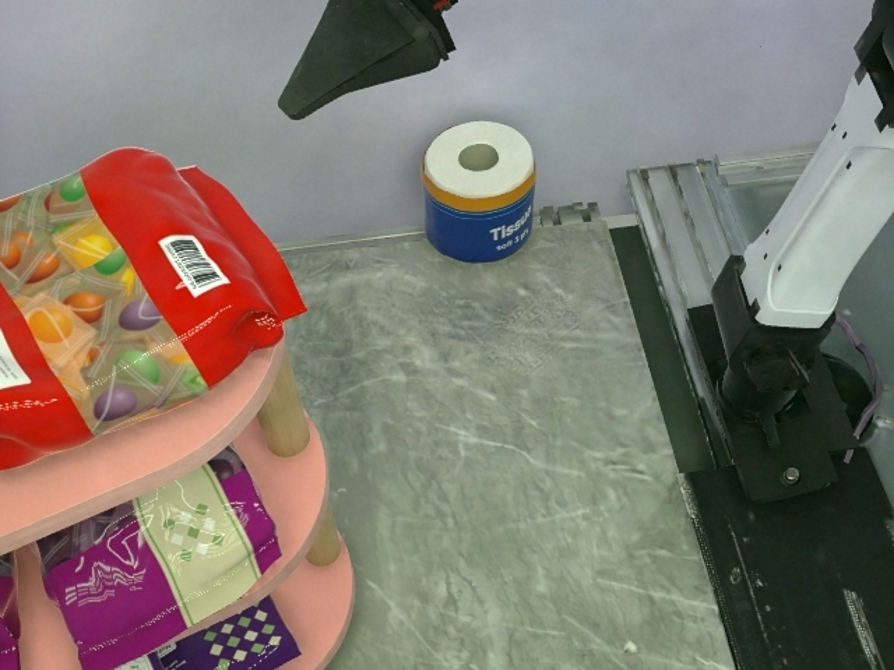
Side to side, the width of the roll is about ten centimetres.
